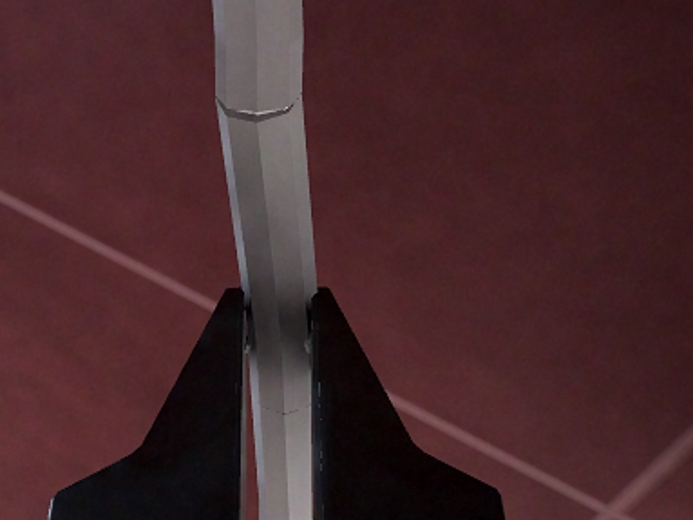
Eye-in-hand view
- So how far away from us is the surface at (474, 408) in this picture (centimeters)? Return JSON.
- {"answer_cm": 56.7}
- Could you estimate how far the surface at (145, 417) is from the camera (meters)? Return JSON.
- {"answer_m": 0.664}
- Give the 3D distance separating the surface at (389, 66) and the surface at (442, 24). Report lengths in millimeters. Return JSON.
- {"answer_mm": 28}
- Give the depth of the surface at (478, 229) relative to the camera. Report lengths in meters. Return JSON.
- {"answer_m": 0.492}
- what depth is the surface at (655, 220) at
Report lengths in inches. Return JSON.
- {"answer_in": 18.1}
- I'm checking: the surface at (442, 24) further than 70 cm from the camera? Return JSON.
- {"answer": false}
